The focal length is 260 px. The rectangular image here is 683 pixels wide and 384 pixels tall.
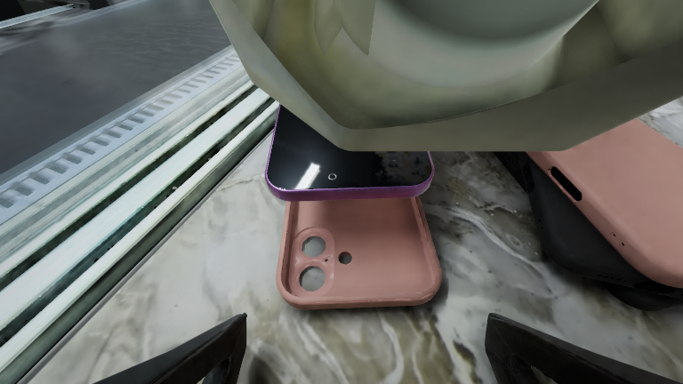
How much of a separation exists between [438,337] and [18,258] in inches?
8.75

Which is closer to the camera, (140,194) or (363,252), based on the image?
(363,252)

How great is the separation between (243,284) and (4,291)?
0.395ft

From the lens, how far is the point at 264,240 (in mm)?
143

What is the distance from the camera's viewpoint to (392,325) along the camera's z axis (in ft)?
0.367

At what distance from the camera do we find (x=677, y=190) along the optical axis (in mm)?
116

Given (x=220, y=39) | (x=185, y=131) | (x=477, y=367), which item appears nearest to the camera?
(x=477, y=367)

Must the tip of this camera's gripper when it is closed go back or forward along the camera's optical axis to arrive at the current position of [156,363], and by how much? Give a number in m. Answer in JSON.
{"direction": "back", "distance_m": 0.039}

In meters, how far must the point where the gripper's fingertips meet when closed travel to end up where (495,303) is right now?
0.064

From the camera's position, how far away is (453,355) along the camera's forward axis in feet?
0.342

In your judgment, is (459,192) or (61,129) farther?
(61,129)

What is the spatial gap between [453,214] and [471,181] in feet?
0.105

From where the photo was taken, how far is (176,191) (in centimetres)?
16.9

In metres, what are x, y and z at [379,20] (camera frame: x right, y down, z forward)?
(0.003, -0.012, 0.018)

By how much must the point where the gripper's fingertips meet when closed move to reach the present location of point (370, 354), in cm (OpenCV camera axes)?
(0.3, 1.4, 0.8)

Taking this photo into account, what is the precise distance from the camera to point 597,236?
0.112 metres

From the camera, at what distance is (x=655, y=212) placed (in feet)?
0.355

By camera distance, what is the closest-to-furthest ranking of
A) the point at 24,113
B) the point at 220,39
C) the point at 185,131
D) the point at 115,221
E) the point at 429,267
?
the point at 429,267
the point at 115,221
the point at 185,131
the point at 24,113
the point at 220,39

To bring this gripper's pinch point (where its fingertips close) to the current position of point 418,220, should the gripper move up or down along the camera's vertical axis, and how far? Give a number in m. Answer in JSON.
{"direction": "up", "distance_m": 0.037}

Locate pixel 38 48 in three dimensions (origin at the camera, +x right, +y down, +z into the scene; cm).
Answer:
(-41.4, -19.6, 35.0)

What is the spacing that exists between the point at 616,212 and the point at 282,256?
147 millimetres

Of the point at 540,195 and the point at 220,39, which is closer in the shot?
the point at 540,195

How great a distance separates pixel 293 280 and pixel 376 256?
0.043m

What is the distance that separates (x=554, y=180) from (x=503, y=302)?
0.224 feet

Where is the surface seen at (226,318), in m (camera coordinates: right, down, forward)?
(-0.052, 0.058, 0.116)

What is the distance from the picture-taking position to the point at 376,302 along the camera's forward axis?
107mm

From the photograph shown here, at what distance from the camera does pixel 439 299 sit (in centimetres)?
11.9
